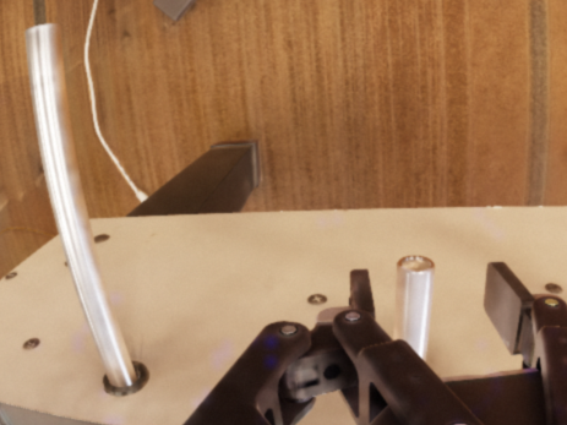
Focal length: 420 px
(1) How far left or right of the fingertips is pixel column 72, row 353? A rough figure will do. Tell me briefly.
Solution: Maybe 20 centimetres left.
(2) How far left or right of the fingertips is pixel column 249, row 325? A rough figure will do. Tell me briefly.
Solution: Maybe 9 centimetres left.
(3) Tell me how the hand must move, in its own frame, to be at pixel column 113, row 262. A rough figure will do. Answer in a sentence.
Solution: It's 23 centimetres left, 6 centimetres down and 15 centimetres forward.
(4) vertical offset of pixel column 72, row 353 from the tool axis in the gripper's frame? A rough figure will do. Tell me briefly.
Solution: 7 centimetres down in the wrist view.
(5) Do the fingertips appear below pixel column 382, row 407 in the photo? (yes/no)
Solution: No.
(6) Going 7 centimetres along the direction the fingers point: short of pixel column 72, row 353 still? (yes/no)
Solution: No.
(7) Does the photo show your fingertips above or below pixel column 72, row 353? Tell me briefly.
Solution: In the photo, the fingertips are above pixel column 72, row 353.
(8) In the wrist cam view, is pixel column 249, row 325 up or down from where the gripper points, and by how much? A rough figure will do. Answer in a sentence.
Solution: Nudge it 6 centimetres down.
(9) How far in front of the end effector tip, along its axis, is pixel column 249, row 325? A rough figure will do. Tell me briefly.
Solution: Around 7 centimetres forward.
